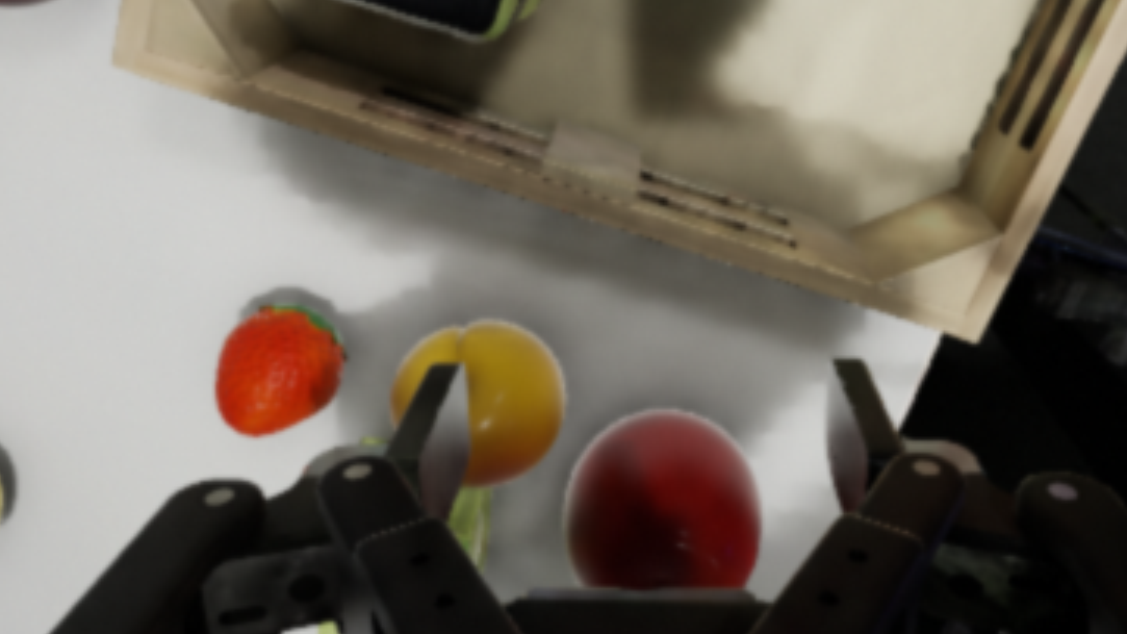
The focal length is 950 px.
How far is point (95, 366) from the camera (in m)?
0.37
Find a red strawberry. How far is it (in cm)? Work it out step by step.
Position in the image: (285, 348)
Endpoints: (250, 316), (302, 419)
Size in pixels = sqrt((302 - 250)^2 + (419 - 316)^2) = 115 px
Physical size ≈ 4.1 cm
Distance from the camera = focal length * physical size / size in pixels = 950 * 4.1 / 115 = 33.9 cm
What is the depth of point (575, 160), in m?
0.30
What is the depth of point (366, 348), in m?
0.37
